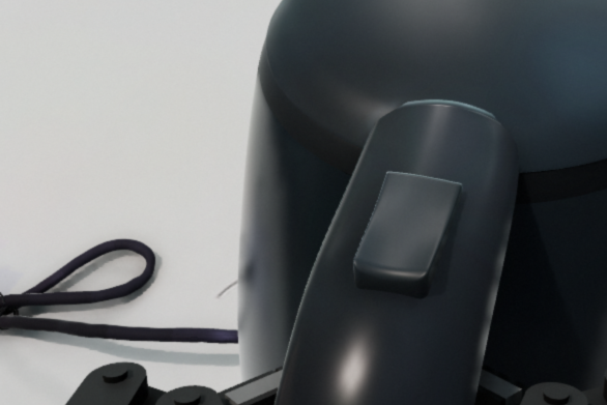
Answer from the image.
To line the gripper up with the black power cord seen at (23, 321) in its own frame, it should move 21 centimeters left and 12 centimeters down.
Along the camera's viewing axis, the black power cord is 46 centimeters out.
